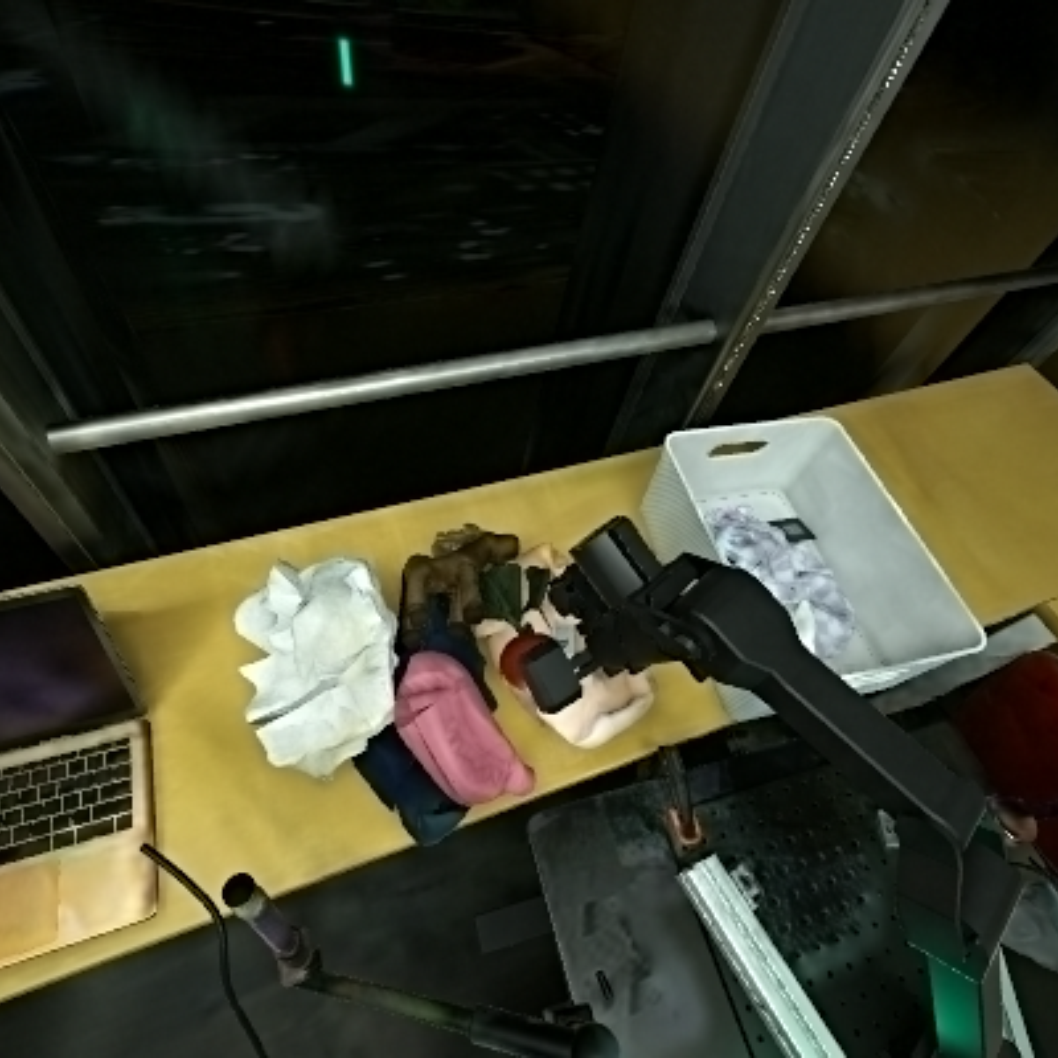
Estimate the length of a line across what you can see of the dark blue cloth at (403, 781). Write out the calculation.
True size ≈ 13.3 cm
Opposite edges: (367, 741), (449, 832)
Size in the image = √((449 - 367)² + (832 - 741)²) = 122 px
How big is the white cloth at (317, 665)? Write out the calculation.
True size ≈ 25.3 cm
Opposite edges: (311, 566), (324, 779)
Size in the image = √((324 - 311)² + (779 - 566)²) = 213 px
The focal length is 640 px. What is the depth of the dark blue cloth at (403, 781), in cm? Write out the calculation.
Depth = focal length × true size / size in the image = 640 × 13.3 / 122 = 69.8 cm
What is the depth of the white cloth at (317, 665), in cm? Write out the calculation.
Depth = focal length × true size / size in the image = 640 × 25.3 / 213 = 76.0 cm
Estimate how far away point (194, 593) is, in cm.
85.5
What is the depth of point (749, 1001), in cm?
65.3
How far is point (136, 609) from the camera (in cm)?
83.3
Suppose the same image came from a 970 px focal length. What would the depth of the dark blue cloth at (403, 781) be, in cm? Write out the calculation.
Depth = focal length × true size / size in the image = 970 × 13.3 / 122 = 105.7 cm
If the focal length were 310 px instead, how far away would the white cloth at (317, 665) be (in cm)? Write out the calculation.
Depth = focal length × true size / size in the image = 310 × 25.3 / 213 = 36.8 cm
